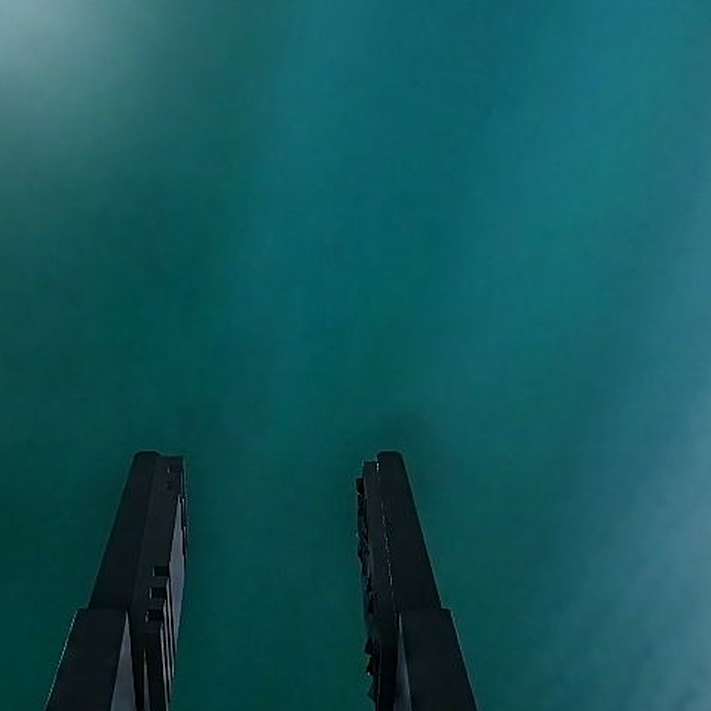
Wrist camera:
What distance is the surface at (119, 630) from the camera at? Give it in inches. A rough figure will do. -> 5 inches.
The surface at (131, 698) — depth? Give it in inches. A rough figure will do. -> 5 inches.
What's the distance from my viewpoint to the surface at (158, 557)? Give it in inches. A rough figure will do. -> 6 inches.
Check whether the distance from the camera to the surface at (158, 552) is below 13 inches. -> Yes.
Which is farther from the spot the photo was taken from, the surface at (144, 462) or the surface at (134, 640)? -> The surface at (144, 462).
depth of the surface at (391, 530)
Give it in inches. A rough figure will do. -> 6 inches.
